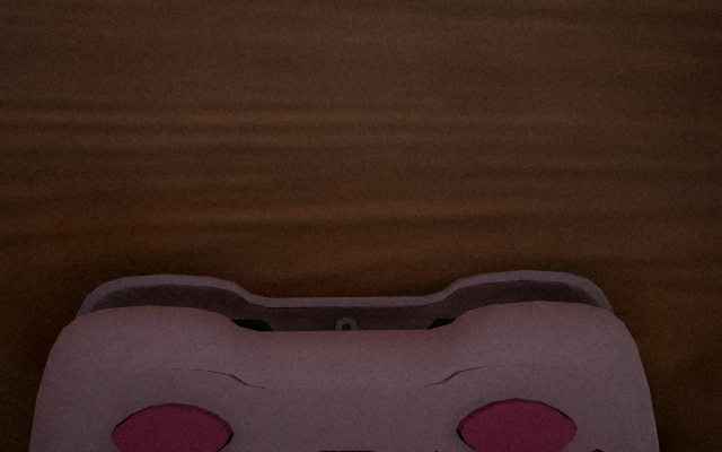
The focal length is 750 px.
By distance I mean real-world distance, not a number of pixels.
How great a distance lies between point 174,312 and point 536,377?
1.97 inches

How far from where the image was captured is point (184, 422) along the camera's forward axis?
9.7cm

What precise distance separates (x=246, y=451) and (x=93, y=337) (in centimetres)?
2.5

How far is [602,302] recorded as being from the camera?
11.7 cm

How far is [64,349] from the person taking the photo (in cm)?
10.0

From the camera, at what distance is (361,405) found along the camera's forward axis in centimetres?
9.8

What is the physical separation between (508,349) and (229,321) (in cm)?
3.9

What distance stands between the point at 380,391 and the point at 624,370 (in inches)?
1.29

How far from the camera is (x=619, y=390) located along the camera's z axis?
10.0 centimetres

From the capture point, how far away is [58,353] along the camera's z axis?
101 mm

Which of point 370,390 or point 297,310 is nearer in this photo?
point 370,390

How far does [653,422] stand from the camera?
0.338ft

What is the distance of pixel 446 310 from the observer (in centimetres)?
12.8

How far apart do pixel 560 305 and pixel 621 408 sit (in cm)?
1.6

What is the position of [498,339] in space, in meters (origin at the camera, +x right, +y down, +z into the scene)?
(0.018, 0.015, 0.100)

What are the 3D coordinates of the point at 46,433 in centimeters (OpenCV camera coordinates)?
(-4.1, 2.7, 9.9)

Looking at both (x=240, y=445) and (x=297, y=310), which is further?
(x=297, y=310)

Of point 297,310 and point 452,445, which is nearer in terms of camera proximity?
point 452,445

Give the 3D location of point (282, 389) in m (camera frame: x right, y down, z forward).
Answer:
(-0.010, 0.021, 0.098)

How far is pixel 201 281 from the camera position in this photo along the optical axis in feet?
0.38
